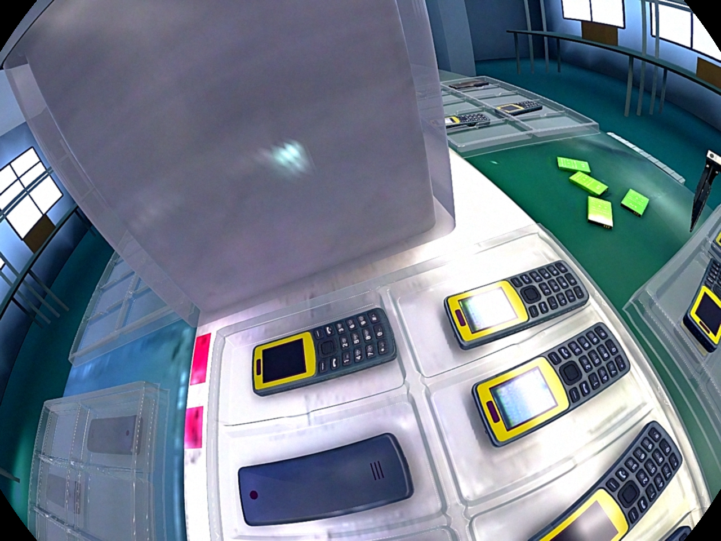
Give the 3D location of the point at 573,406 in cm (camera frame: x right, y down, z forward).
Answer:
(13.8, 8.8, 13.8)

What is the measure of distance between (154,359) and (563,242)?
1.667ft

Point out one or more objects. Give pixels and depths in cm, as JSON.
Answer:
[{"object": "tray", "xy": [99, 434], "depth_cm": 21.2}, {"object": "phone", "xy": [630, 459], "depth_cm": 9.7}]

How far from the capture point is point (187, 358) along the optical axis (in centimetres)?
28.7

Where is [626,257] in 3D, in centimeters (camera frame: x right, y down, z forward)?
(28.6, -1.4, 21.9)

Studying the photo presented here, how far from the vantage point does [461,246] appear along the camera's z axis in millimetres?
277

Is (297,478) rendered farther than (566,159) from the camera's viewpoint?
No

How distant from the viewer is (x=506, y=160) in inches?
15.28

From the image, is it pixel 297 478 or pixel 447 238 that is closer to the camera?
pixel 297 478

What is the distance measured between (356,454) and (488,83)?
0.94 m

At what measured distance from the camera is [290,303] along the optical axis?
285mm

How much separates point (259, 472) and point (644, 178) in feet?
1.99

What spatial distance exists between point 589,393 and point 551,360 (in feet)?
0.12

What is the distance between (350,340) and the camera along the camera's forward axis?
0.22 metres

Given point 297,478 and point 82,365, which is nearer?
point 297,478

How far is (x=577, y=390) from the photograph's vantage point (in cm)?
14.3

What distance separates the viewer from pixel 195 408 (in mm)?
223

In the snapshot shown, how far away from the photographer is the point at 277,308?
285mm
